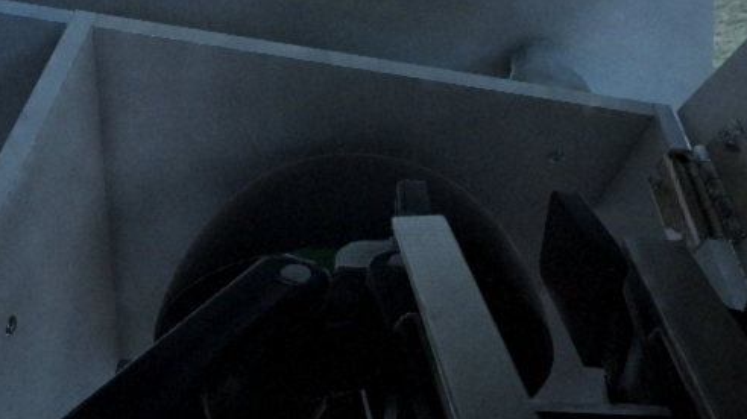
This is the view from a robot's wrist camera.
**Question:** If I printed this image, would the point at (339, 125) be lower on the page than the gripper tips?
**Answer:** No.

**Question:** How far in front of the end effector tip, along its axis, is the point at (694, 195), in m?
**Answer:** Around 0.103 m to go.

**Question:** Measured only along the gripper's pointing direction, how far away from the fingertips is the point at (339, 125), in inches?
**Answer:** About 5.9 in.

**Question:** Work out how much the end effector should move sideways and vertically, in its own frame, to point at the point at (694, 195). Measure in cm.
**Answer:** In the gripper's own frame, pointing the fingers straight at the point at (694, 195) calls for a shift of 9.8 cm right and 3.8 cm down.

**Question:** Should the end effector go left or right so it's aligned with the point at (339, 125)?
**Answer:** Left, judging by the image.

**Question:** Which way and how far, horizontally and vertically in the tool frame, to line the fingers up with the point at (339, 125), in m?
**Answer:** The gripper should go 0.038 m left and 0.027 m down.

